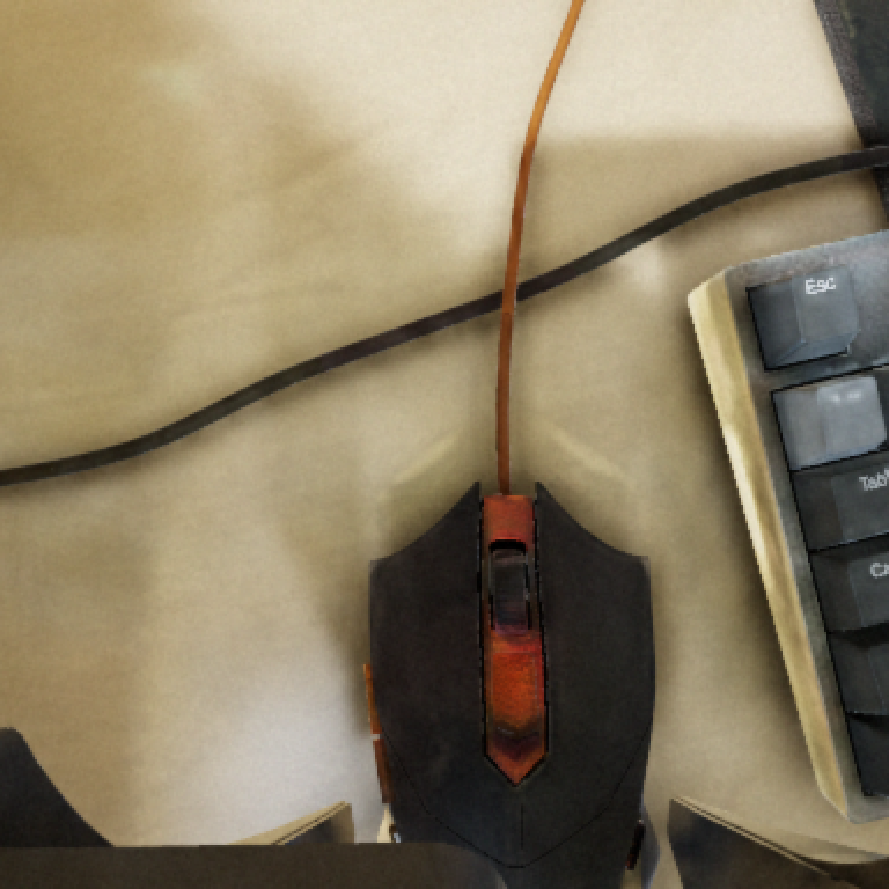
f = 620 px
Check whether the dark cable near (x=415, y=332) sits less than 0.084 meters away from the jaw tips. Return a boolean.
False

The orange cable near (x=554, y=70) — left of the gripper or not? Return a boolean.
False

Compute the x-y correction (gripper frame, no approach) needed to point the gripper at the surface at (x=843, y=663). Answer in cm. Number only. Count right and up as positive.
(7.5, 3.7)

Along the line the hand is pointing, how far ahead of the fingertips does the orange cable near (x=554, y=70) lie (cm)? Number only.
9.1

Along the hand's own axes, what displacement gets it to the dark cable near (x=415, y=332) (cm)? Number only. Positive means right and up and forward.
(-2.5, 10.4, 5.8)

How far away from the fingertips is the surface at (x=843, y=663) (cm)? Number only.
8.4

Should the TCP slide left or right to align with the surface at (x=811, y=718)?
right

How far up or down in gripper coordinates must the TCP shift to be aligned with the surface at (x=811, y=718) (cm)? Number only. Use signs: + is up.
1.8

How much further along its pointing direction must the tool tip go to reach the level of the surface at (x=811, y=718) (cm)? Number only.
1.2

